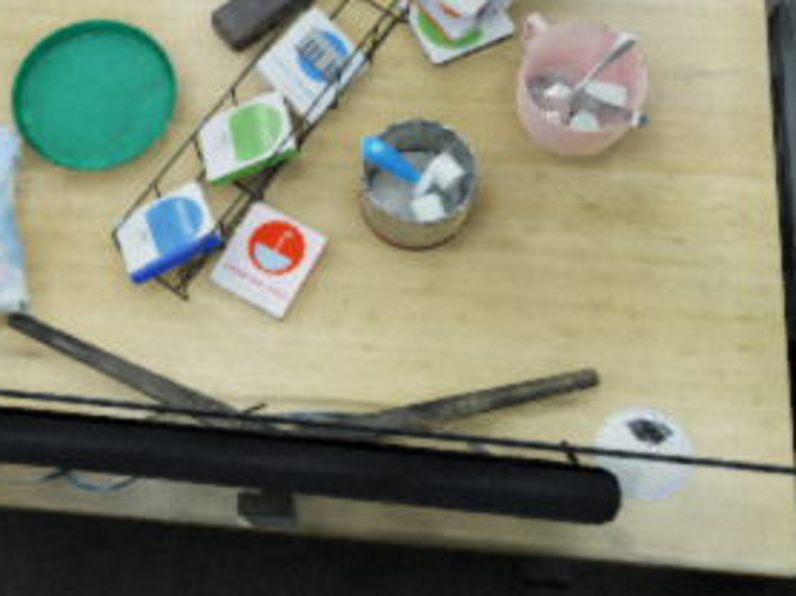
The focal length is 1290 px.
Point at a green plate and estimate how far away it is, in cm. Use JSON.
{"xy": [64, 87], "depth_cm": 144.6}
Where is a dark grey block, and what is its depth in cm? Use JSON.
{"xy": [236, 21], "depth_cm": 143.4}
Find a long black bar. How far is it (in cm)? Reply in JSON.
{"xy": [181, 454], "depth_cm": 88.8}
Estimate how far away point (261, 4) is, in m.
1.440
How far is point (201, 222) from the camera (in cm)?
132.3
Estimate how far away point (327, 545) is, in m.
1.967
